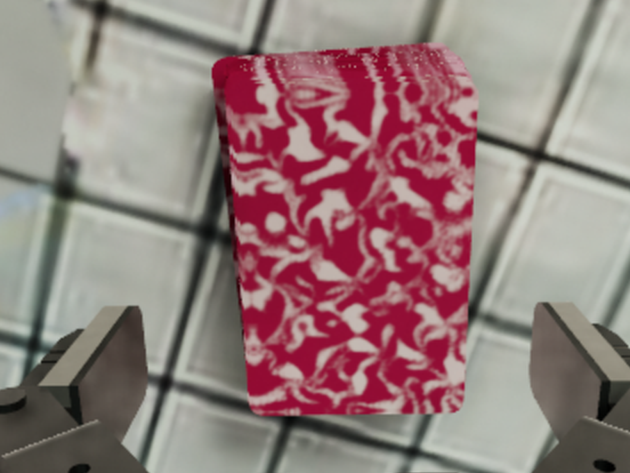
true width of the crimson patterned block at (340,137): 2 in
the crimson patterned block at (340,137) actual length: 4 in
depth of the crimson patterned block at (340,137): 6 in
